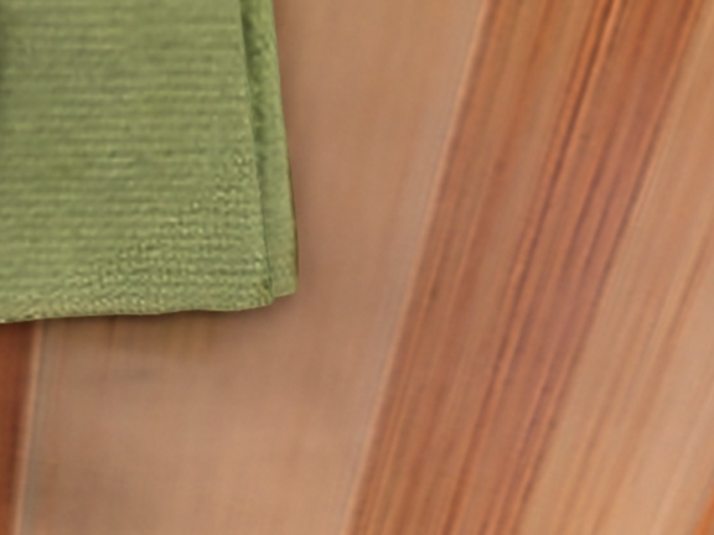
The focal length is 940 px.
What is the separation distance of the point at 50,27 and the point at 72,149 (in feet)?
0.057

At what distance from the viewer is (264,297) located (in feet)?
0.484

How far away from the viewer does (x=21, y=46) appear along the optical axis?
0.433 ft

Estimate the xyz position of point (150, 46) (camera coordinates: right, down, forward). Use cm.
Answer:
(-2.9, -3.1, 13.2)

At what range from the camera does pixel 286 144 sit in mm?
142

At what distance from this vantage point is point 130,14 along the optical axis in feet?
0.429

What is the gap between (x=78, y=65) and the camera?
133 millimetres

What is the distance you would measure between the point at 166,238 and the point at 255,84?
27 millimetres

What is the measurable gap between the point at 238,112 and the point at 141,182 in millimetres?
18

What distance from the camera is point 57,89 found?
0.134 meters

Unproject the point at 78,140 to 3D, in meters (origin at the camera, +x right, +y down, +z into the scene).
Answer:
(-0.041, -0.019, 0.137)

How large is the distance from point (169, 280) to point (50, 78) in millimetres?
35

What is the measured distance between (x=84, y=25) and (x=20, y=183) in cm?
2.6

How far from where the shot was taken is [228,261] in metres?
0.145

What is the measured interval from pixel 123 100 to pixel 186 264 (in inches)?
1.05

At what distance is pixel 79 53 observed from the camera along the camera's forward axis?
13.3 centimetres

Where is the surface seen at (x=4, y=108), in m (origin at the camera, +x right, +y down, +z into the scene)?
(-0.051, -0.023, 0.135)

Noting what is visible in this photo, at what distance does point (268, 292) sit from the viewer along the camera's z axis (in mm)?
147
